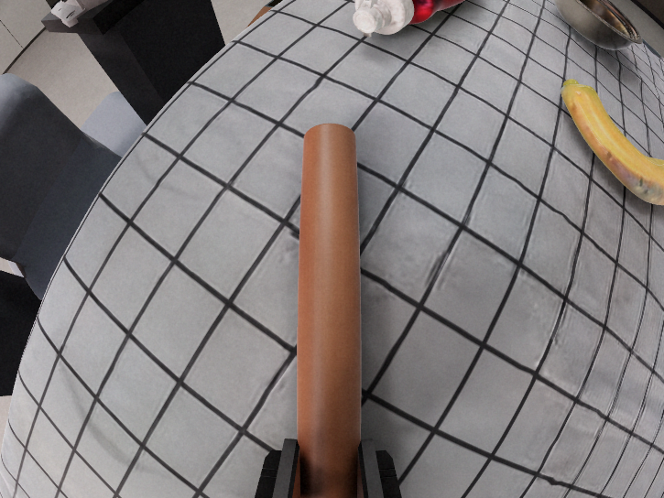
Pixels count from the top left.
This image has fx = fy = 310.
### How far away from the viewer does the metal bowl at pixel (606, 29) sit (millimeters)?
approximately 171 millimeters

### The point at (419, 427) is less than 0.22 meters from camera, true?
yep

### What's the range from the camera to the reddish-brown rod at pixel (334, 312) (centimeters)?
approximately 11.3 centimeters

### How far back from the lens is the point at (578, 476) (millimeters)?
approximately 109 millimeters

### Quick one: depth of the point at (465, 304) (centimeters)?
approximately 13.9 centimeters

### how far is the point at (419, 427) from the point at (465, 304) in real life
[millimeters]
approximately 63 millimeters

